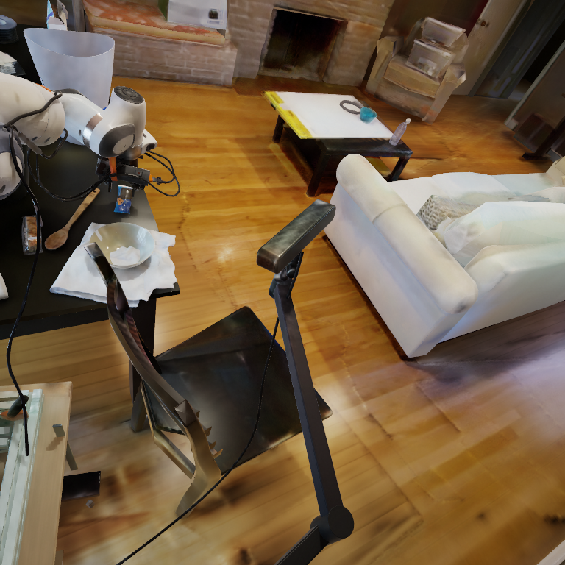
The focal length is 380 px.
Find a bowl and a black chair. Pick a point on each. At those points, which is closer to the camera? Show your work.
Bowl: at (132, 234), depth ≈ 110.8 cm
Black chair: at (223, 381), depth ≈ 128.2 cm
Depths: 110.8 < 128.2
Answer: bowl
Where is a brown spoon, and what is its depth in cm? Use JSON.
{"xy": [53, 240], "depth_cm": 108.0}
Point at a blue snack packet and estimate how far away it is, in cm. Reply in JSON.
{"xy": [121, 206], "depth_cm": 122.8}
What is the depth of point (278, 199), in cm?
279.6
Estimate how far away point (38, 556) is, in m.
0.664
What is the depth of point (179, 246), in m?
2.235
